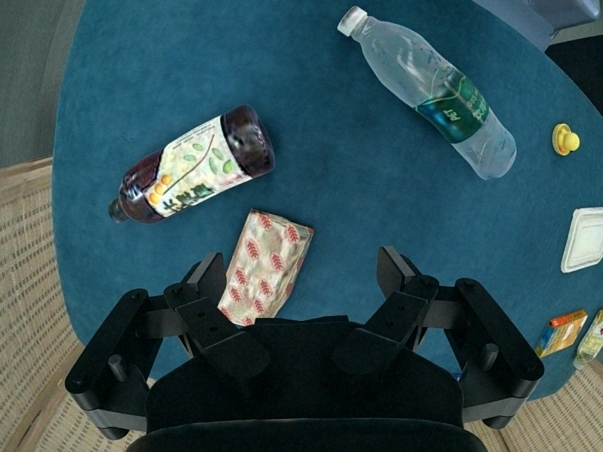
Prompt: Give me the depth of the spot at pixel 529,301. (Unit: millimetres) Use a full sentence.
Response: Relative to the camera, the spot at pixel 529,301 sits at a depth of 351 mm.

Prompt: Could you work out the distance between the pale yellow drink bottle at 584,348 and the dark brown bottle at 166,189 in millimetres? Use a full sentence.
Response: A straight line from the pale yellow drink bottle at 584,348 to the dark brown bottle at 166,189 would be 961 mm long.

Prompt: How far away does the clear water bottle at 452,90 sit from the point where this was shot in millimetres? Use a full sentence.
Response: The camera is separated from the clear water bottle at 452,90 by 196 mm.

